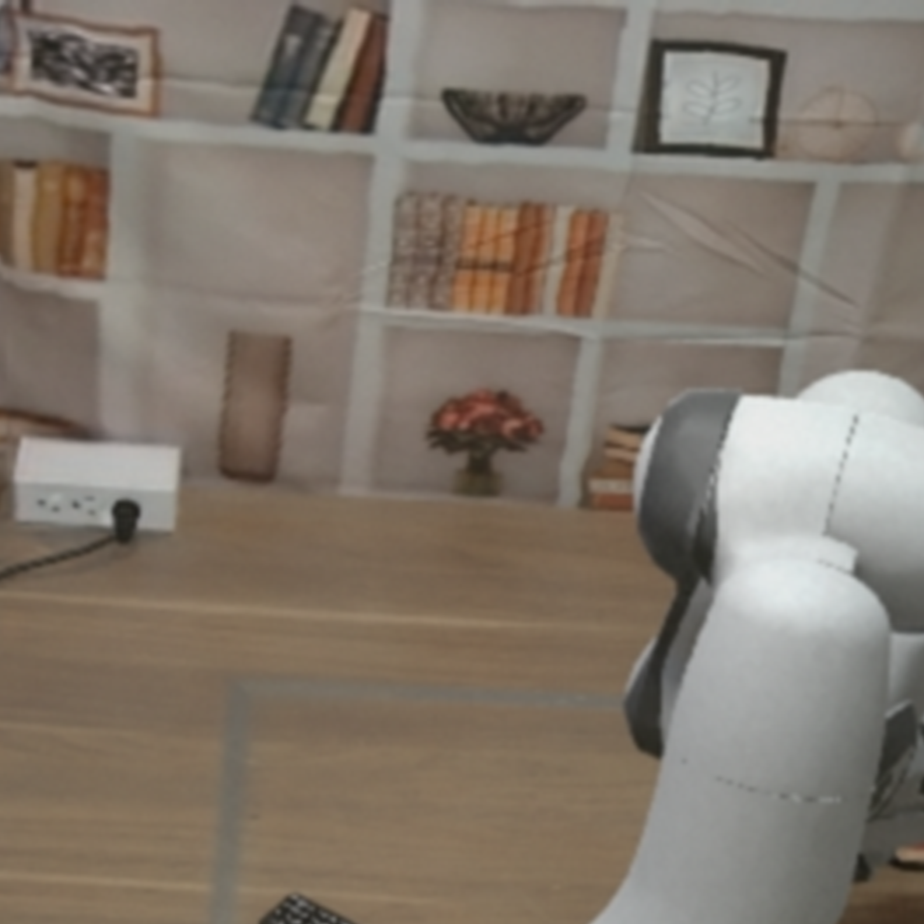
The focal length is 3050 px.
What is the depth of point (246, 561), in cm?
259.5
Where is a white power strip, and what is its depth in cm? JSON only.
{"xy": [50, 481], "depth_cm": 259.0}
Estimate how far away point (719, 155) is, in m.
2.493
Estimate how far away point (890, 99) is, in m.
2.472
